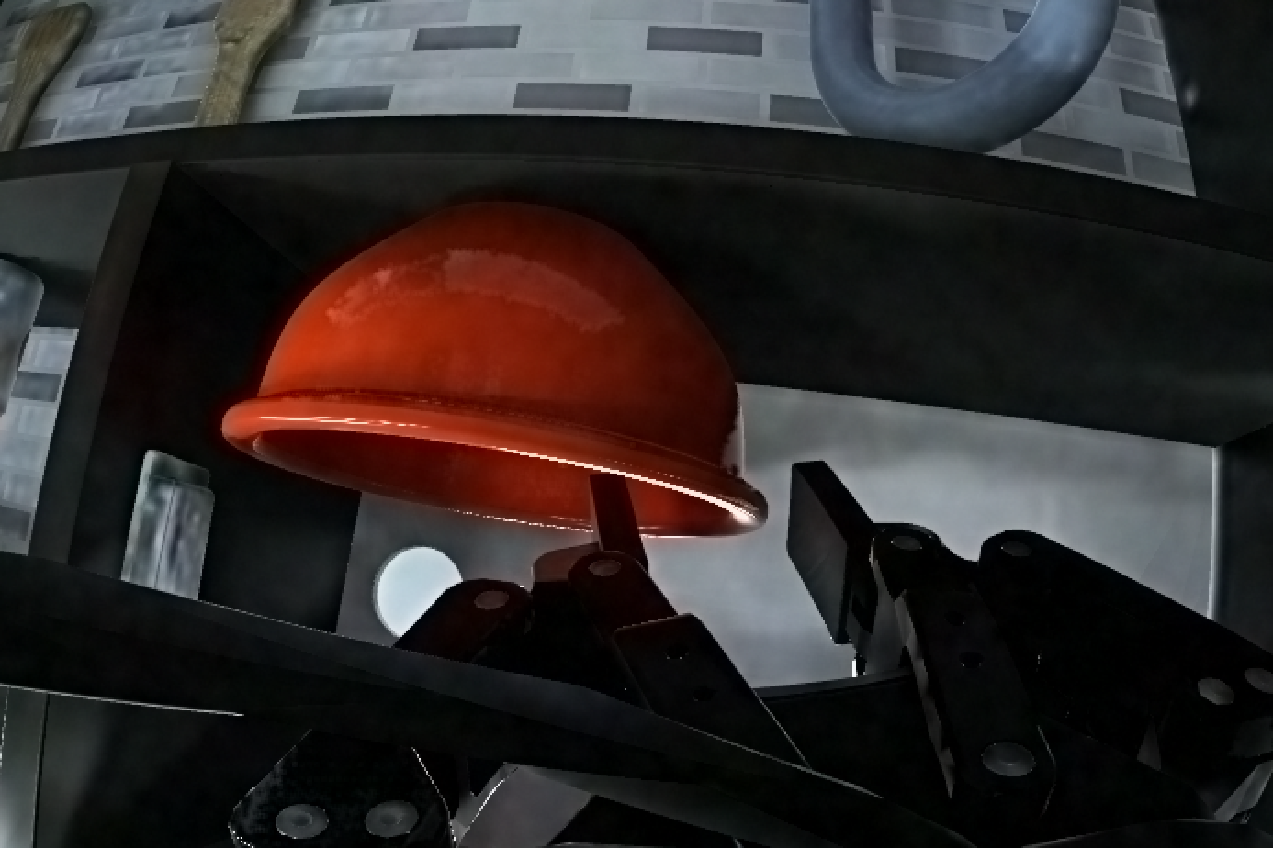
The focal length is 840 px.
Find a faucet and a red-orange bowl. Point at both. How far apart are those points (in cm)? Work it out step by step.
Faucet: at (917, 118), depth ≈ 16.2 cm
Red-orange bowl: at (467, 351), depth ≈ 12.3 cm
Gap in the image plane ≈ 11.3 cm
Depth gap = 16.2 - 12.3 = 3.9 cm
Straight-line distance = sqrt(gap in the image plane^2 + depth gap^2) = sqrt(11.3^2 + 3.9^2) = 12.0 cm
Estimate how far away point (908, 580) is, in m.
0.114
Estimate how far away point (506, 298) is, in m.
0.127
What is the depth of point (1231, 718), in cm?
7.3
